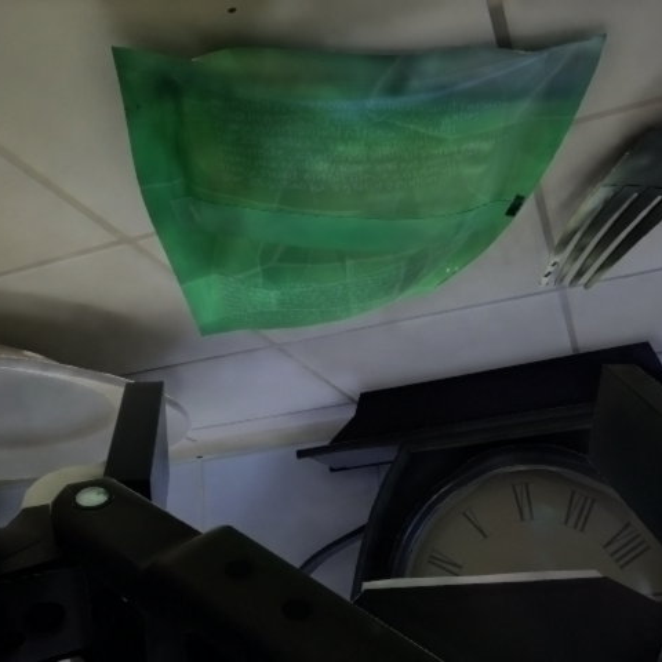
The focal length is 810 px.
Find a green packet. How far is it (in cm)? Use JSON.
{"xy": [261, 141], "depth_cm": 15.9}
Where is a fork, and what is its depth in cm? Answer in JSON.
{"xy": [658, 152], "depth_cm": 19.8}
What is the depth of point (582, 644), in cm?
8.8
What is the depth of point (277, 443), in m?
0.483
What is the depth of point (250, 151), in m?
0.160
